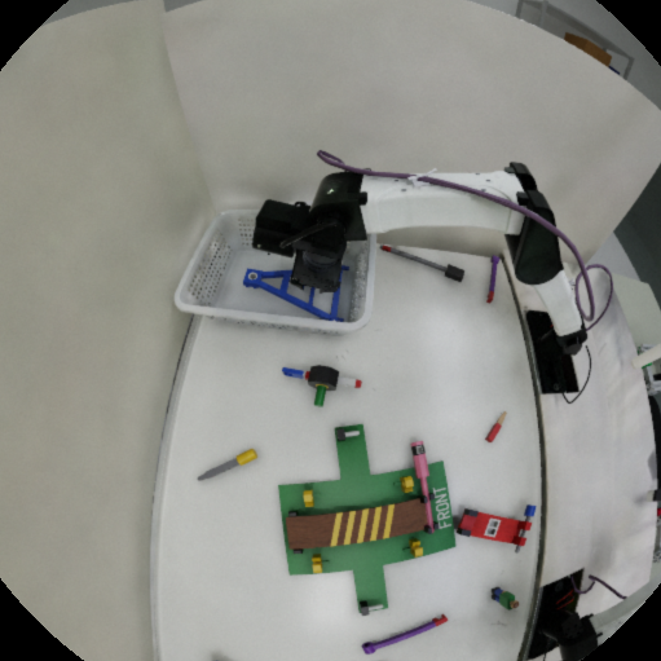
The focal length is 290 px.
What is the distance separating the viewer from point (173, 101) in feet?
1.159

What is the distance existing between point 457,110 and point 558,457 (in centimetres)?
68.0

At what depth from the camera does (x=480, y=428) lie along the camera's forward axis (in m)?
0.456

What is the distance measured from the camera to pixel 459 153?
44.6cm

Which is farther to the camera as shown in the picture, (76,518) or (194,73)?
(194,73)

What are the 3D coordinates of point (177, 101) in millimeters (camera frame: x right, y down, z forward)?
(-288, -426, 364)

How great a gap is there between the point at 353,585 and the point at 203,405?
0.409 meters

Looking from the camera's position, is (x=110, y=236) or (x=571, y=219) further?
(x=571, y=219)

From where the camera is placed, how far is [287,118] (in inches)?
16.65

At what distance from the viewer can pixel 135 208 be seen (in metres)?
0.346

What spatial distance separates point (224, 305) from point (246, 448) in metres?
0.294

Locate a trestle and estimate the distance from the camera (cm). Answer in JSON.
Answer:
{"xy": [285, 287], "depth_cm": 55.8}

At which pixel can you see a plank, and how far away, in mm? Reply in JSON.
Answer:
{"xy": [352, 527], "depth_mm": 363}

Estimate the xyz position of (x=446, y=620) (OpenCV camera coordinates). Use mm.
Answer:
(192, 486, 277)

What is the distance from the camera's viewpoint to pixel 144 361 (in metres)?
0.415

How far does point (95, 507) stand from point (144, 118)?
1.924 feet

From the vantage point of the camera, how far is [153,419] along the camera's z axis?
1.431 ft

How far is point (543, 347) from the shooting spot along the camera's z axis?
1.615ft

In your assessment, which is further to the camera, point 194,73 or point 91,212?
point 194,73
